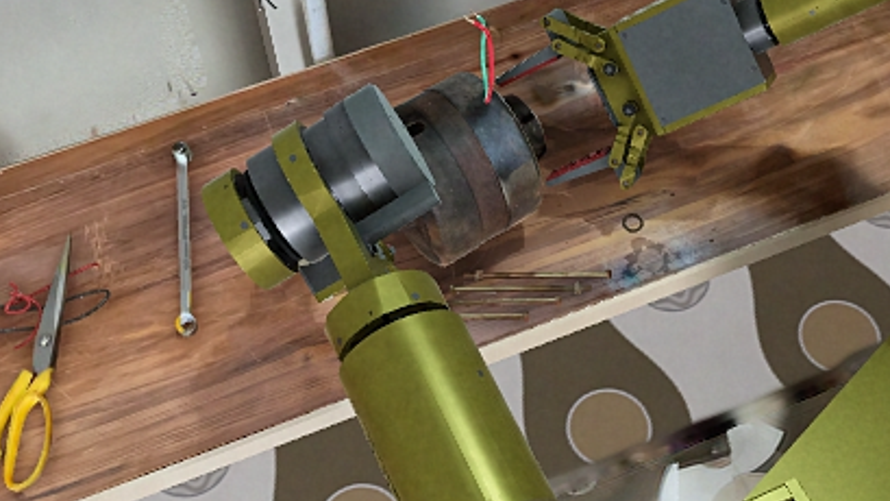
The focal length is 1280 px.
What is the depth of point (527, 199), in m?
1.009
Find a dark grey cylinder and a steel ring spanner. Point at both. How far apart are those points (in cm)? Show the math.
Dark grey cylinder: at (514, 168), depth ≈ 98.6 cm
Steel ring spanner: at (181, 216), depth ≈ 107.2 cm
Difference in the image plane ≈ 27.9 cm
Depth difference = 107.2 - 98.6 = 8.6 cm
Distance = √(difference in the image plane² + depth difference²) = √(27.9² + 8.6²) = 29.2 cm
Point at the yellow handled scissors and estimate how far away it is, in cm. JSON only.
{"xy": [46, 358], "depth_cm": 101.8}
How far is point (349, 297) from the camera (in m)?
0.604
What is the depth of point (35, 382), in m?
1.005
